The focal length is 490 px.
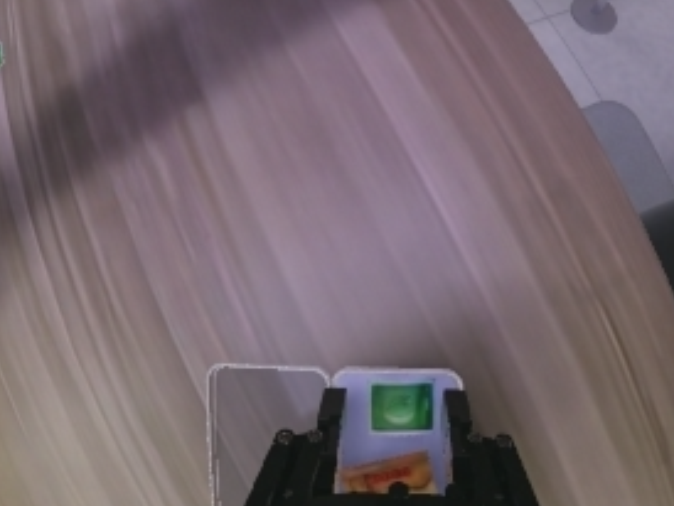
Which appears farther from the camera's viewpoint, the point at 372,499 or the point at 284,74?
the point at 284,74

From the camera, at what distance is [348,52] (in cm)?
23.3

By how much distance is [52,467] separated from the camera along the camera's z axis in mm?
227

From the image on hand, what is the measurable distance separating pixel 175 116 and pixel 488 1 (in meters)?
0.174

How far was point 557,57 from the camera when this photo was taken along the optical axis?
38.16 inches

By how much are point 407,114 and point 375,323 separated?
3.93 inches

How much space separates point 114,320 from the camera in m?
0.231

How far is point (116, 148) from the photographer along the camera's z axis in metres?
0.242

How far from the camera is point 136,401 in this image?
225 mm

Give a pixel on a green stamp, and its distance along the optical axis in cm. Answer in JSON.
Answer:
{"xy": [387, 416], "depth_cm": 20.1}

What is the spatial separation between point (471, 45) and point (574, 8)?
1.009 metres

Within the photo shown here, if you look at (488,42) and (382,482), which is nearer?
(382,482)

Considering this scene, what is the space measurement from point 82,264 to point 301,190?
4.88 inches

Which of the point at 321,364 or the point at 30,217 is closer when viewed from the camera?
the point at 321,364

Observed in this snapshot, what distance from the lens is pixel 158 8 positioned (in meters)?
0.251

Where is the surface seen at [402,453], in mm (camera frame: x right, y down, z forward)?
(28, 88, 201)

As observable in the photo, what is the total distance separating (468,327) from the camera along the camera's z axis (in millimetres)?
211

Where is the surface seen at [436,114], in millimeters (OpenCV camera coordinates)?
(46, -67, 224)
